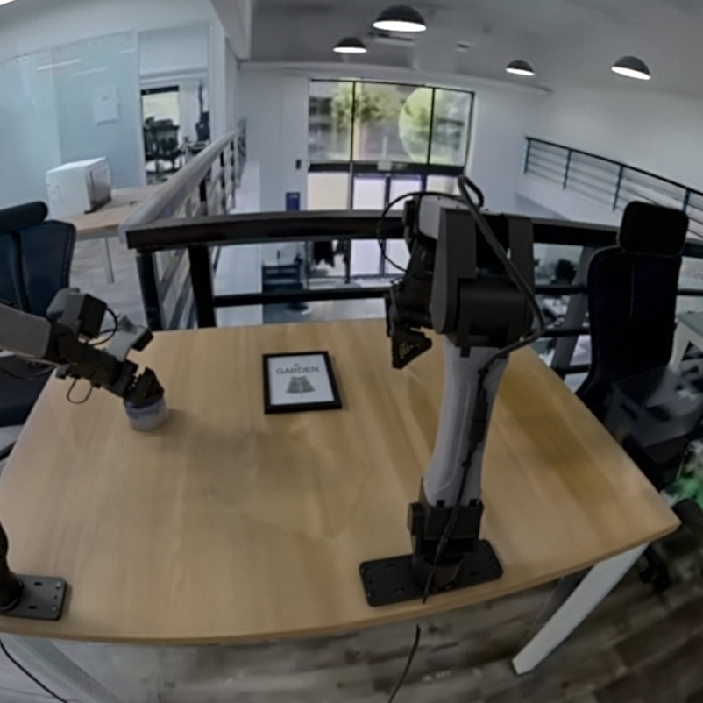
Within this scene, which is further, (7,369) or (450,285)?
(7,369)

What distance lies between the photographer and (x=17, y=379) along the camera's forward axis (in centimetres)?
133.9

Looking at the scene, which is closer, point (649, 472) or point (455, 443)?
point (455, 443)

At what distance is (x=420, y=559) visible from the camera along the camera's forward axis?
523 millimetres

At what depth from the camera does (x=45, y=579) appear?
475 mm

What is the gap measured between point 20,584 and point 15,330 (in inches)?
14.06

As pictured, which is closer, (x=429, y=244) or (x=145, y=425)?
(x=429, y=244)

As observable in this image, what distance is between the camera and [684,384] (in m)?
1.311

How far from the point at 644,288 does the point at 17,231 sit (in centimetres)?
237.1

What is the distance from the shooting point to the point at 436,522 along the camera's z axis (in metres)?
0.490

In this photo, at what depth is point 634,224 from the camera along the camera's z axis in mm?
1087

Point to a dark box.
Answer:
[685, 410]

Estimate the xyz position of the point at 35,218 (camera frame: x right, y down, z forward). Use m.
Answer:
(-1.175, -0.506, 1.339)

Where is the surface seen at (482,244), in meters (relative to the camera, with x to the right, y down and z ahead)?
(0.134, -0.110, 0.437)

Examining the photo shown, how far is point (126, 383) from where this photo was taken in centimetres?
68.0

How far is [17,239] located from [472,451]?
6.057 ft

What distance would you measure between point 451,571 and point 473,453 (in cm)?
17.6

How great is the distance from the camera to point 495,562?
57.1cm
